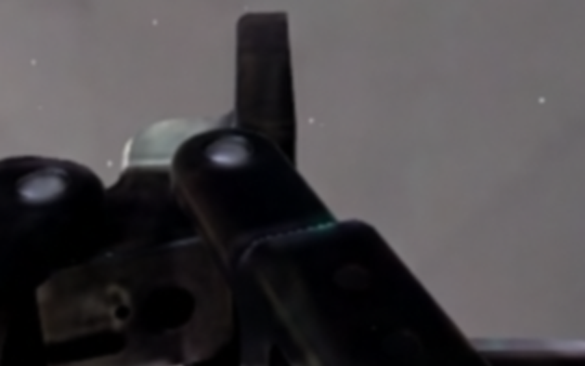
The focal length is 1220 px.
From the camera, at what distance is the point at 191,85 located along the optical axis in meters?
0.327

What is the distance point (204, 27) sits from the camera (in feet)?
1.036

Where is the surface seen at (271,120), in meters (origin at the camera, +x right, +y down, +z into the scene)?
(-0.002, -0.007, 0.132)

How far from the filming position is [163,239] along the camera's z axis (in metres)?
0.119

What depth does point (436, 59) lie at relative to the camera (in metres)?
0.324

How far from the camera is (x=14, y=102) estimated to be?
0.329m

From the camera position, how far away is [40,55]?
1.049 feet

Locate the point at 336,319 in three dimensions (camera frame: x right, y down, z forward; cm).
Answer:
(0.3, 1.0, 9.2)

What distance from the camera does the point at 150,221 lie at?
0.399 feet

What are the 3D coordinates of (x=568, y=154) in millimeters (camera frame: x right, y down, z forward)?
(78, -8, 346)

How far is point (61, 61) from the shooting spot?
1.054 ft

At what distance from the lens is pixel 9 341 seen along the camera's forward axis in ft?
0.399
